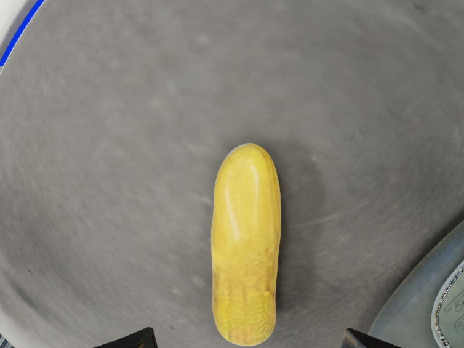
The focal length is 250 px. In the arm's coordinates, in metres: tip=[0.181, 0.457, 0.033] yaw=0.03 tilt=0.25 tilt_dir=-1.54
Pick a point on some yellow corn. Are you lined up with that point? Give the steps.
Yellow corn: pixel (235, 295)
Where the gripper would land: (250, 257)
Error right in the picture ≈ -0.008 m
Error up in the picture ≈ -0.026 m
Picture right, in the arm's axes = (cos(yaw), sin(yaw)) = (cos(0.03), sin(0.03)) = (1.000, 0.030)
Picture up, in the arm's axes = (-sin(yaw), cos(yaw)) = (-0.030, 1.000)
Move = error right · picture right + error up · picture up = -0.008 · (1.000, 0.030) + (-0.026) · (-0.030, 1.000) = (-0.007, -0.026) m
Target = tip + move = (0.181, 0.457) + (-0.007, -0.026) = (0.174, 0.431) m
Length of the move = √((-0.007)² + (-0.026)²) = 0.027 m
Lined up (within 0.02 m)? 0.027 ≥ 0.02, so no
